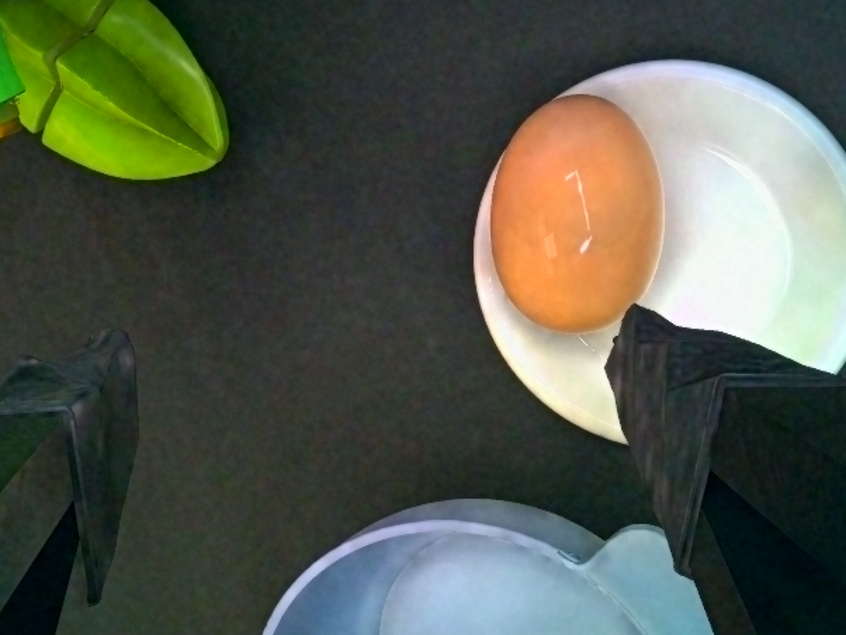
the green toy @ (x=107, y=122) span across: 48 mm
